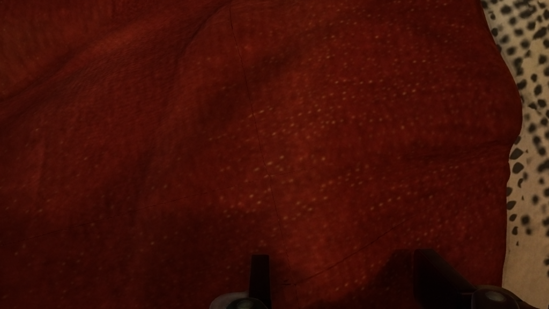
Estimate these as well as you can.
Operator: For this image, determine the depth of the spot at pixel (495, 3).
Robot: 0.204 metres
Operator: If you measured straight from the spot at pixel (213, 190) to the spot at pixel (16, 82) with a ruler, what would you get?
Robot: 0.206 metres
Operator: How much more distant than the spot at pixel (541, 22) is the spot at pixel (16, 82)?
Robot: 0.076 metres
Operator: What's the distance from my viewpoint to the spot at pixel (213, 190)?
Robot: 0.164 metres
Operator: Please determine how far apart the spot at pixel (541, 22) and the spot at pixel (440, 272) are.
Robot: 0.151 metres
Operator: How far is the spot at pixel (545, 66) to the spot at pixel (495, 3)?
Robot: 0.043 metres
Operator: Distance from camera: which is greater, the spot at pixel (424, 255) or the spot at pixel (545, 66)?
Robot: the spot at pixel (545, 66)
